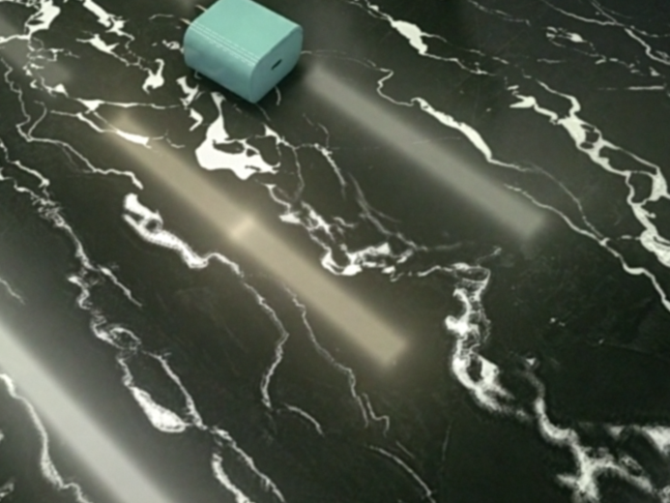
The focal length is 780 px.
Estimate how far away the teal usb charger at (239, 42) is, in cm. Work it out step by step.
Real size ≈ 5.3 cm
Opposite edges: (197, 18), (288, 72)
Size in pixels = √((288 - 197)² + (72 - 18)²) = 106 px
Distance = focal length · real size / size in pixels = 780 · 5.3 / 106 = 39.0 cm
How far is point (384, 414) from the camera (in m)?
0.30
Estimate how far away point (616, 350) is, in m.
0.31
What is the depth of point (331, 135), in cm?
37.2
